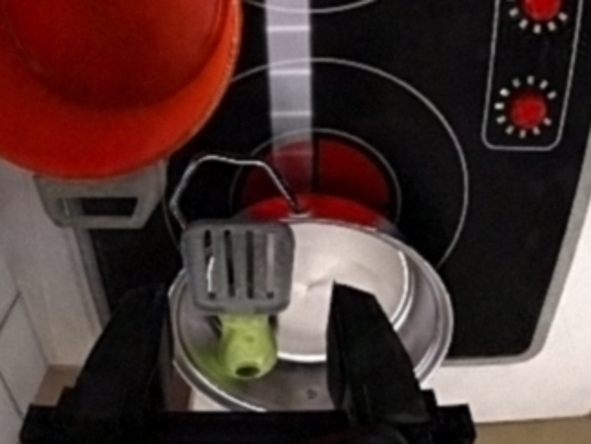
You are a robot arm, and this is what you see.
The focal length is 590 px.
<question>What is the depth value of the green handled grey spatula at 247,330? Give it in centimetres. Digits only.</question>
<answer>20.0</answer>
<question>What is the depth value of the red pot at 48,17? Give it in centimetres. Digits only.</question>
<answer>16.3</answer>
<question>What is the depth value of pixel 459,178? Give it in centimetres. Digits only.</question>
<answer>19.8</answer>
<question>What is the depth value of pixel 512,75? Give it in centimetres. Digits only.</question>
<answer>17.7</answer>
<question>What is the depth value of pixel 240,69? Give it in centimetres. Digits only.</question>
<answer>17.8</answer>
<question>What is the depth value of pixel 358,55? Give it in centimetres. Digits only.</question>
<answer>17.5</answer>
